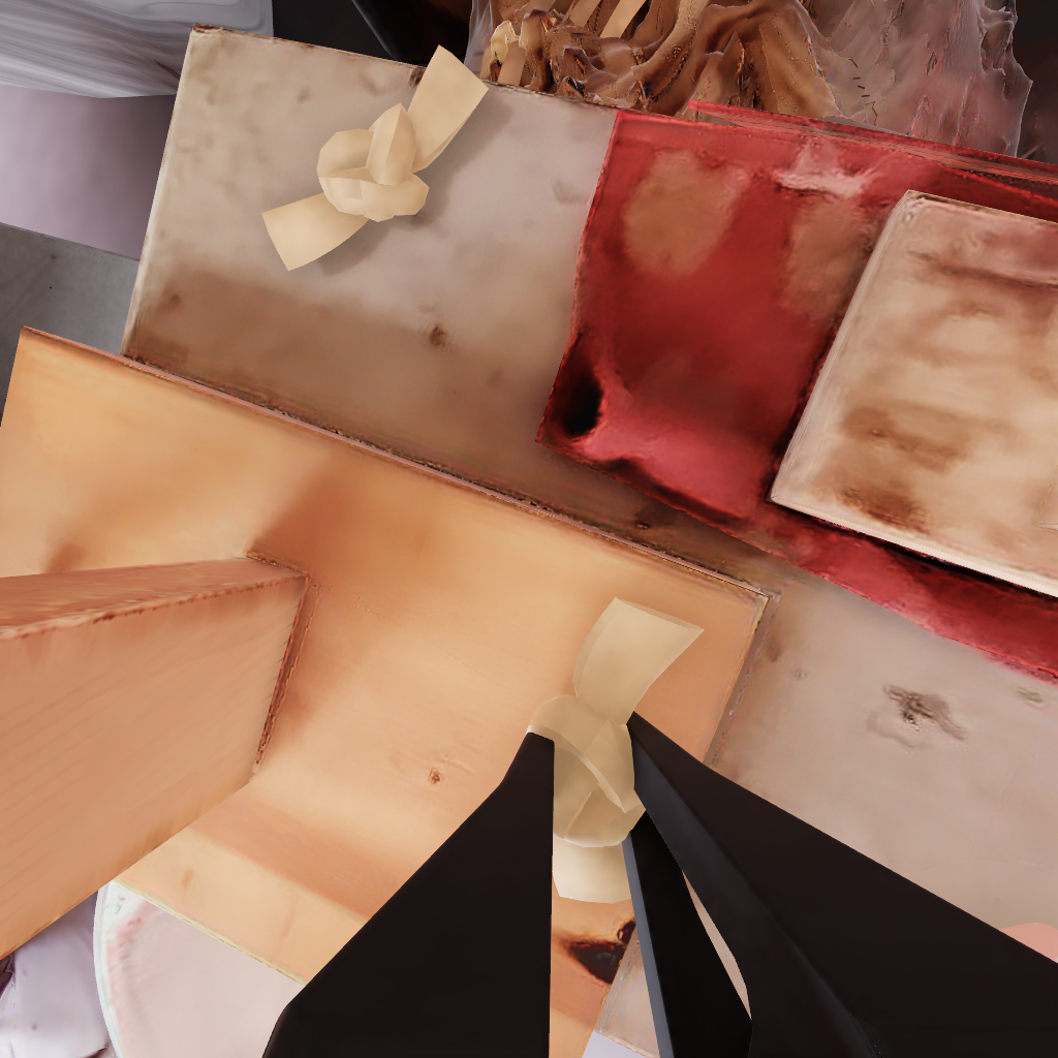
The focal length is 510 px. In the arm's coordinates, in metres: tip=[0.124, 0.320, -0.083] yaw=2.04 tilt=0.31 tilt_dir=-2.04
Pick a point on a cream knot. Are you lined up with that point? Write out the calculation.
Cream knot: at (363, 165)
Spot straight below the gripper: (585, 715)
Offset right in the image ≈ -0.058 m
Offset up in the image ≈ 0.136 m
Image right, in the arm's axes = (cos(yaw), sin(yaw)) = (cos(2.04), sin(2.04)) = (-0.452, 0.892)
Image up, in the arm's axes = (-sin(yaw), cos(yaw)) = (-0.892, -0.452)
Move = offset right × image right + offset up × image up = -0.058 × (-0.452, 0.892) + 0.136 × (-0.892, -0.452) = (-0.095, -0.113) m
Goal = tip + move = (0.124, 0.320) + (-0.095, -0.113) = (0.029, 0.207) m
Length of the move = √((-0.095)² + (-0.113)²) = 0.148 m
Lined up (within 0.02 m)? 0.148 ≥ 0.02, so no
